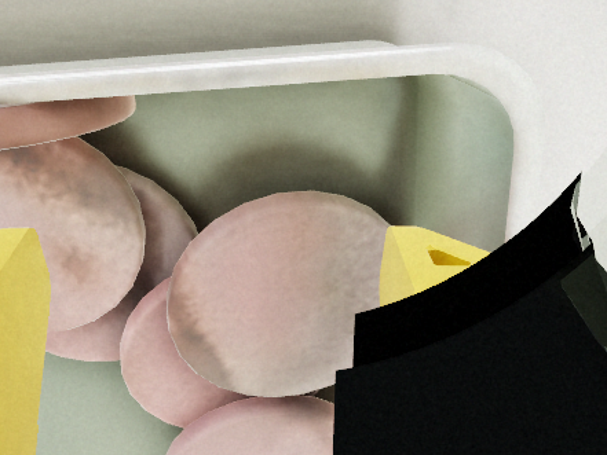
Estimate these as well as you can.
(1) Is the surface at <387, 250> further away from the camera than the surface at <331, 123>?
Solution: No.
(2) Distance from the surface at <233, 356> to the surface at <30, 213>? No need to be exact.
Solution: Around 6 cm.
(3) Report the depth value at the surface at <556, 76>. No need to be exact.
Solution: Around 18 cm.
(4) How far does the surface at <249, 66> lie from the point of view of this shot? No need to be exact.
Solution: Around 12 cm.
